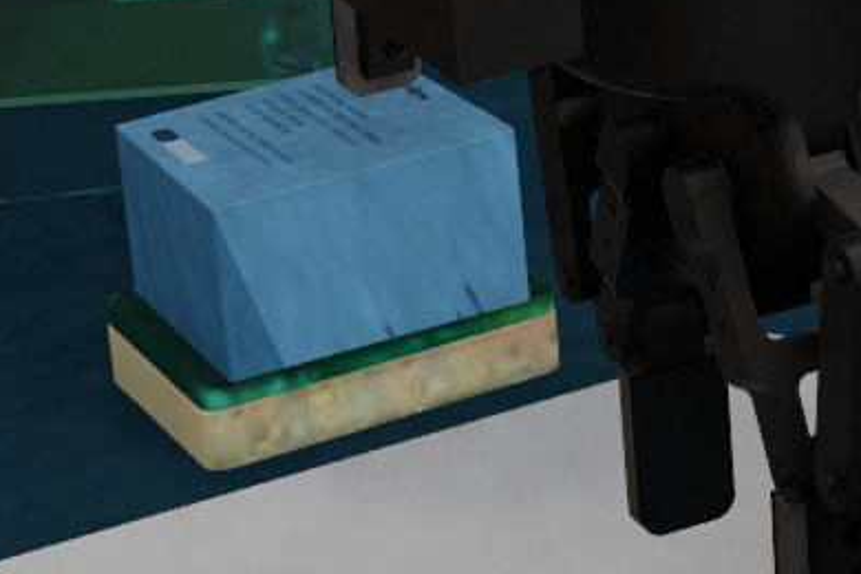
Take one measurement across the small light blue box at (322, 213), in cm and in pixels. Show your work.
Real size ≈ 11.6 cm
Edges: (132, 265), (516, 162)
Size in pixels = √((516 - 132)² + (265 - 162)²) = 398 px
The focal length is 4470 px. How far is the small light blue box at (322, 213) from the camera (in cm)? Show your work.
Distance = focal length × real size / size in pixels = 4470 × 11.6 / 398 = 130.3 cm
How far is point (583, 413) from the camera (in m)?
1.23
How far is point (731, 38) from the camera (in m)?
0.83
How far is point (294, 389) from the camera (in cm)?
123.5
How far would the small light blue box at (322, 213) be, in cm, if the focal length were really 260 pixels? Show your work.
Distance = focal length × real size / size in pixels = 260 × 11.6 / 398 = 7.6 cm
